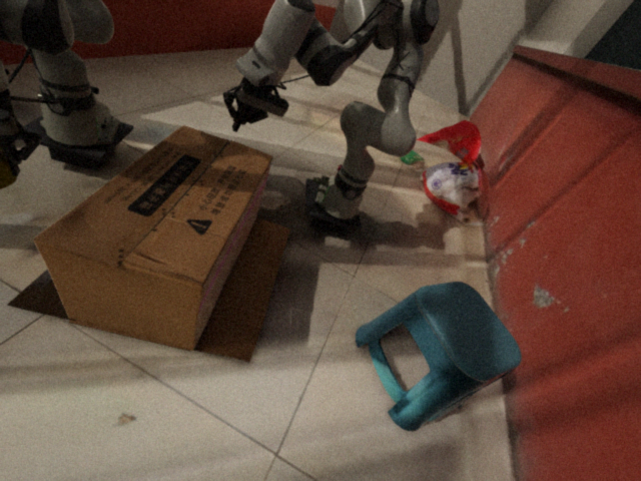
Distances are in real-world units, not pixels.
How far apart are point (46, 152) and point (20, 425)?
85.5cm

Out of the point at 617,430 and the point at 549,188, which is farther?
the point at 549,188

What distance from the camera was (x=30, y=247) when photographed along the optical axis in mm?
739

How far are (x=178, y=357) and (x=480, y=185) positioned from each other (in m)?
1.65

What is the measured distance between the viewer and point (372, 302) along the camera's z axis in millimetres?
1023

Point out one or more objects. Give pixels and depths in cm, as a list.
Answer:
- brown cardboard box (159, 255): 53.7 cm
- blue plastic stool (469, 325): 71.7 cm
- red white plastic bag (465, 201): 163.1 cm
- green plastic bag (418, 159): 199.2 cm

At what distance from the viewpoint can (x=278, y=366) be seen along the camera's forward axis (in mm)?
754

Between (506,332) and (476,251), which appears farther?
(476,251)

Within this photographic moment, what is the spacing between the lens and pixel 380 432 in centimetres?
73.0

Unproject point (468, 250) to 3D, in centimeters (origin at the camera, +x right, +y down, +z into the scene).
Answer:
(77.2, 5.0, 151.3)

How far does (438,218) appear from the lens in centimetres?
163.3

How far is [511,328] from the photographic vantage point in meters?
1.08

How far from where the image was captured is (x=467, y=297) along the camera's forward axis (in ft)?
2.60

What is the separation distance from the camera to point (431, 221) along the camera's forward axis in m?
1.58

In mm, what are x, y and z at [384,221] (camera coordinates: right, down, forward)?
(310, -90, 1411)

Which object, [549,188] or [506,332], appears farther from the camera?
[549,188]

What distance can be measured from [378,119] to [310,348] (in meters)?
0.71

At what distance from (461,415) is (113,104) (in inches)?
70.40
